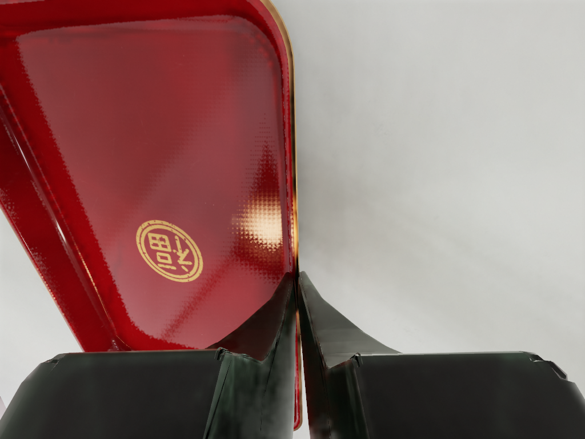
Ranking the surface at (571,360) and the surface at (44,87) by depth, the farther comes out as the surface at (571,360).
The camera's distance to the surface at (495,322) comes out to 0.181 m.
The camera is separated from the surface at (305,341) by 0.102 m.
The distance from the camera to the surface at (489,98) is 0.124 m.
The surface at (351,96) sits 0.136 m from the camera.
